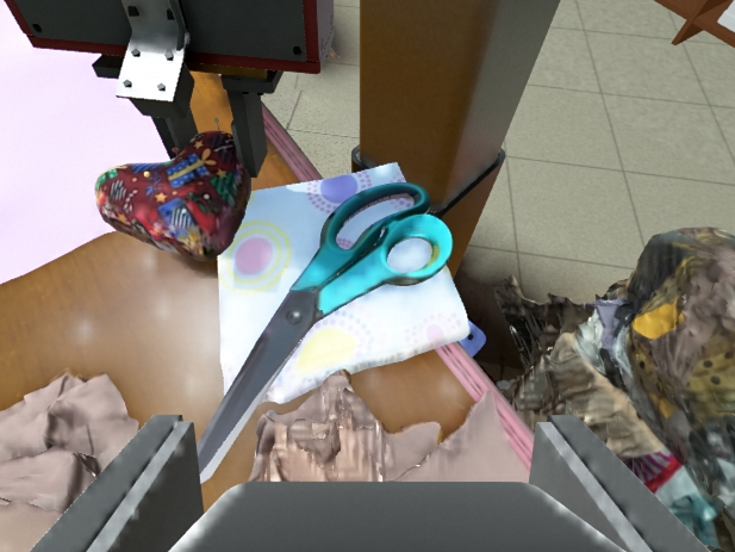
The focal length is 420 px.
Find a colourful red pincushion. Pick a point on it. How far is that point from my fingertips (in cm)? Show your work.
Where the fingertips would meet: at (364, 470), depth ~ 9.9 cm
Colourful red pincushion: at (192, 224), depth ~ 23.6 cm
Forward = object depth - fingertip depth = 23.6 - 9.9 = 13.7 cm
Right of the fingertips ~ -9.4 cm
Down from the fingertips ~ -7.8 cm
Total distance = sqrt(forward**2 + right**2 + down**2) = sqrt(13.7**2 + (-9.4)**2 + (-7.8)**2) = 18.4 cm
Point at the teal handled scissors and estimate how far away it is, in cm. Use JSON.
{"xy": [342, 277], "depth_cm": 25.9}
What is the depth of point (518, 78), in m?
0.451
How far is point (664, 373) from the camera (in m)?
0.616
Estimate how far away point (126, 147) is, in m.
0.344
